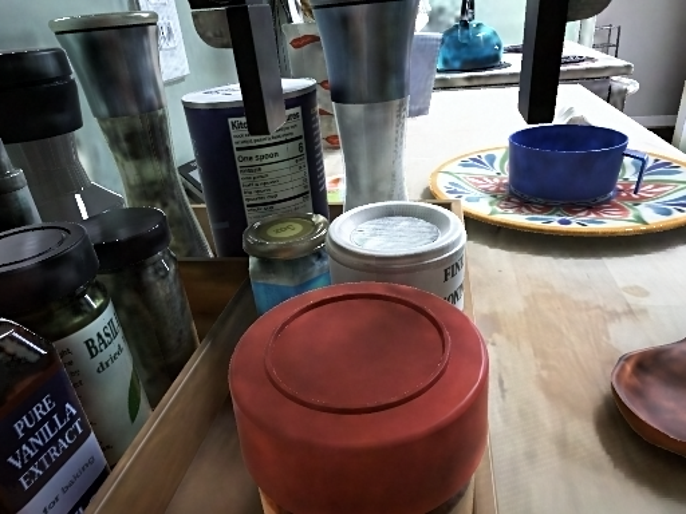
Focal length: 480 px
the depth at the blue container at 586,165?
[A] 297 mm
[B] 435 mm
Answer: B
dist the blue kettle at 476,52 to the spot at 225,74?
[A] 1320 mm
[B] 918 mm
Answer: B
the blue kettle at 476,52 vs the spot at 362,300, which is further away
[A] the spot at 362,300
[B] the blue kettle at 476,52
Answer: B
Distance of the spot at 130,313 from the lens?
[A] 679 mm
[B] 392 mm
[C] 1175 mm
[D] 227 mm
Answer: D
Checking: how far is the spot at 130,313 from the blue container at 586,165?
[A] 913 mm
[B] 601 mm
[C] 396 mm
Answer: C
